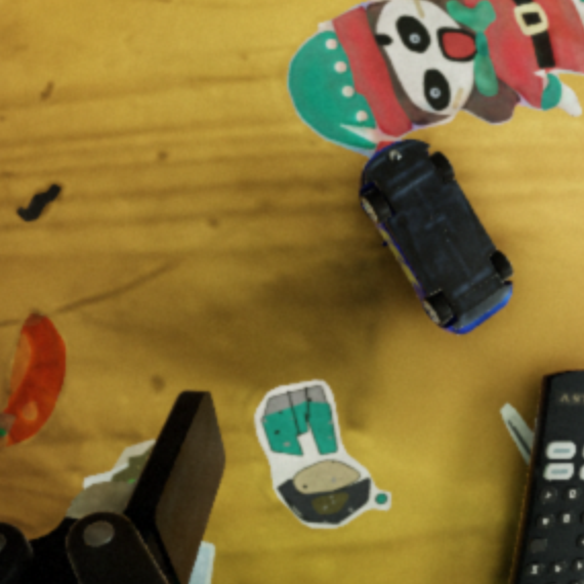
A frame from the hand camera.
[request] Depth estimate for the toy car near 414,218, please. (in centimetres)
[reply] Roughly 19 cm
[request] Let me know the depth of pixel 480,300. (in centimetres)
[reply] Roughly 20 cm
[request] Looking at this photo, what's the depth of pixel 1,568 (centimetres)?
[reply] Roughly 8 cm
